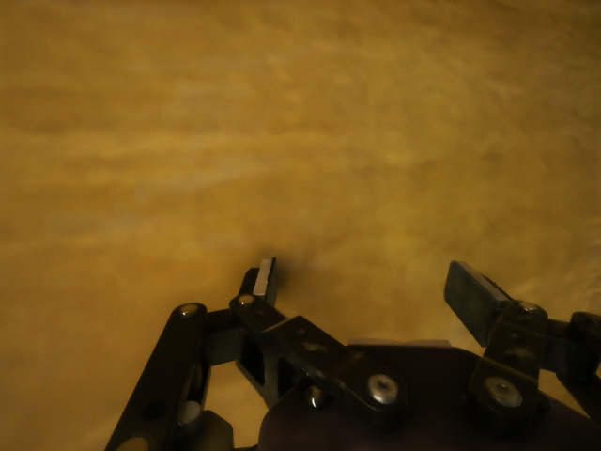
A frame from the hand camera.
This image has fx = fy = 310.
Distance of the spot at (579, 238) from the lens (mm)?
275 millimeters
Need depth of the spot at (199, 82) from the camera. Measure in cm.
14.1 centimeters
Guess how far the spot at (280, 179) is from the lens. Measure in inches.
6.3 inches
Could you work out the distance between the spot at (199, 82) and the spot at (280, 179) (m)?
0.058 meters
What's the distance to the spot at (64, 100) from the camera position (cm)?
12.2 centimeters
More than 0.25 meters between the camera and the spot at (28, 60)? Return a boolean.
false
